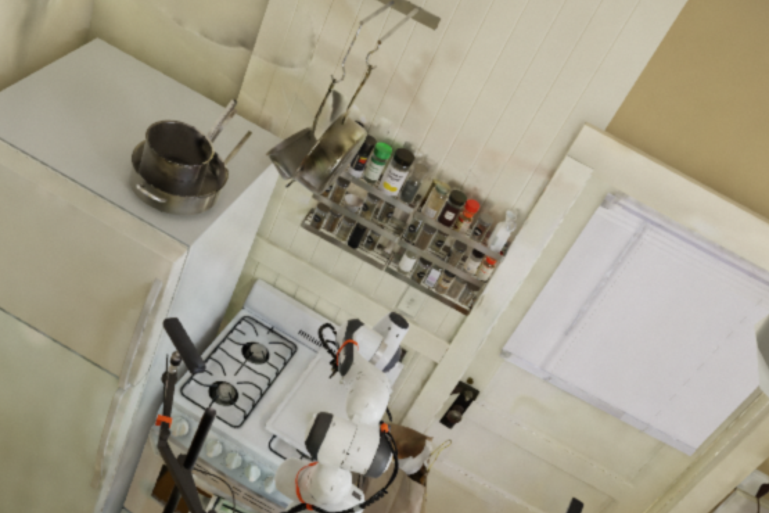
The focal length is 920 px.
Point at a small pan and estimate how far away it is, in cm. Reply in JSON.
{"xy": [184, 146], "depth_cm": 255.8}
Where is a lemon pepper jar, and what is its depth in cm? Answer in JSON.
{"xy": [401, 165], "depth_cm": 279.3}
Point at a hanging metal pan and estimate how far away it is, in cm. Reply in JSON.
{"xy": [316, 176], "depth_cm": 254.9}
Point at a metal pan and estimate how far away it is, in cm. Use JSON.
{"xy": [216, 174], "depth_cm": 260.7}
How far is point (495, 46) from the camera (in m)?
2.576
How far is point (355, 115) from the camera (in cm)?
284.8
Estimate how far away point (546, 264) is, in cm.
302.3
